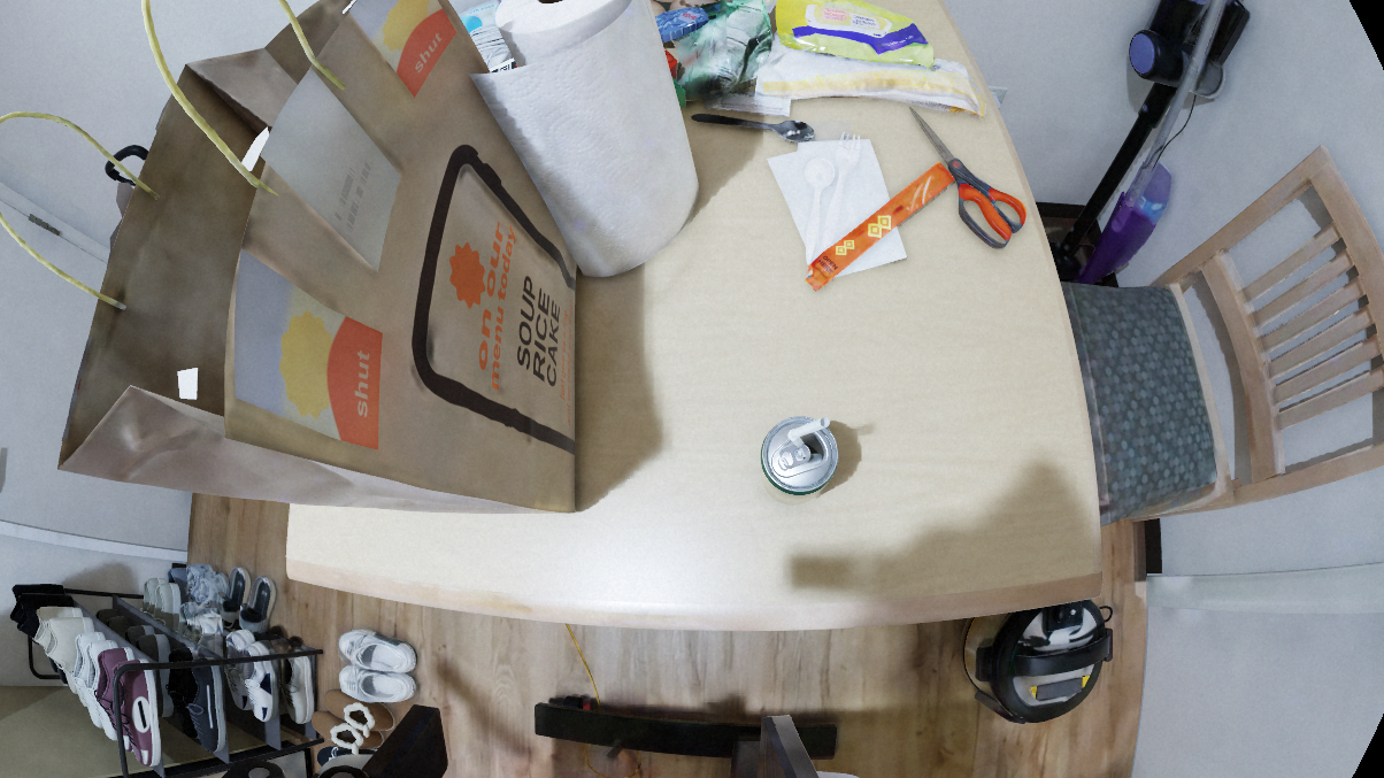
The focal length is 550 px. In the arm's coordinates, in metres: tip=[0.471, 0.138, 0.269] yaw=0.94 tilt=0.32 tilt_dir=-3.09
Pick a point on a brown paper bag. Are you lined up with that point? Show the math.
Brown paper bag: pixel (352, 285)
Going straight down, the gripper lands at: (712, 609)
Offset right in the picture ≈ -0.136 m
Offset up in the picture ≈ 0.167 m
Picture right, in the arm's axes = (cos(yaw), sin(yaw)) = (cos(0.94), sin(0.94)) = (0.590, 0.808)
Picture up, in the arm's axes = (-sin(yaw), cos(yaw)) = (-0.808, 0.590)
Move = offset right × picture right + offset up × picture up = -0.136 × (0.590, 0.808) + 0.167 × (-0.808, 0.590) = (-0.215, -0.011) m
Target = tip + move = (0.471, 0.138) + (-0.215, -0.011) = (0.256, 0.127) m
Distance to move = √((-0.215)² + (-0.011)²) = 0.215 m
Lined up (within 0.02 m)? 0.215 ≥ 0.02, so no
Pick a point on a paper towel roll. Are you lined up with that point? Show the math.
Paper towel roll: pixel (600, 138)
Going straight down, the gripper lands at: (712, 609)
Offset right in the picture ≈ -0.055 m
Offset up in the picture ≈ 0.342 m
Picture right, in the arm's axes = (cos(yaw), sin(yaw)) = (cos(0.94), sin(0.94)) = (0.590, 0.808)
Picture up, in the arm's axes = (-sin(yaw), cos(yaw)) = (-0.808, 0.590)
Move = offset right × picture right + offset up × picture up = -0.055 × (0.590, 0.808) + 0.342 × (-0.808, 0.590) = (-0.309, 0.157) m
Target = tip + move = (0.471, 0.138) + (-0.309, 0.157) = (0.162, 0.295) m
Distance to move = √((-0.309)² + 0.157²) = 0.347 m
Lined up (within 0.02 m)? 0.347 ≥ 0.02, so no
